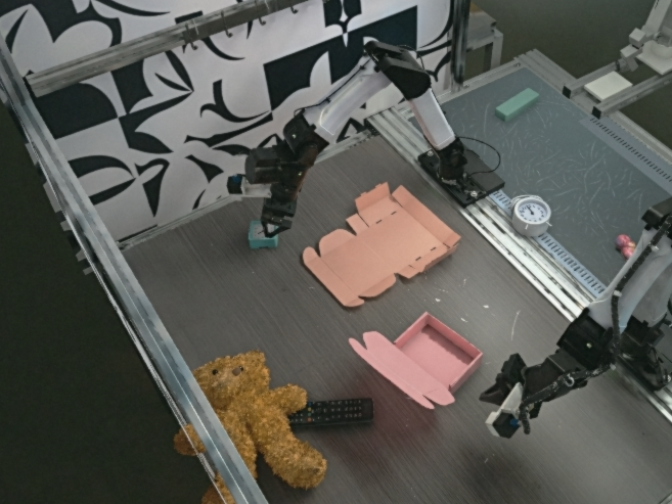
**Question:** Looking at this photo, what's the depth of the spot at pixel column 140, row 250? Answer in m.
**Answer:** About 1.72 m.

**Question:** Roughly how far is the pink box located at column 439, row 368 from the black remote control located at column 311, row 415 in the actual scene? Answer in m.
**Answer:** 0.27 m or so.

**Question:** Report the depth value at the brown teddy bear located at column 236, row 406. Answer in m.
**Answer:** I'd estimate 1.37 m.

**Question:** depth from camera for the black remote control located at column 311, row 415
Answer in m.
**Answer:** 1.40 m.

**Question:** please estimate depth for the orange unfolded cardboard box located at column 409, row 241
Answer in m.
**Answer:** About 1.67 m.

